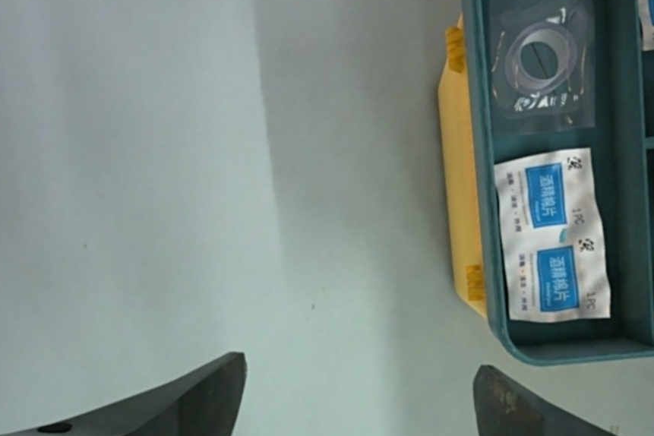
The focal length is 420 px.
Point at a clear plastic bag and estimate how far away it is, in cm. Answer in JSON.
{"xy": [530, 86], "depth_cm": 21.3}
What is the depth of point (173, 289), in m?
0.40
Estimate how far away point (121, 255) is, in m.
0.40
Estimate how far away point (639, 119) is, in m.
0.20
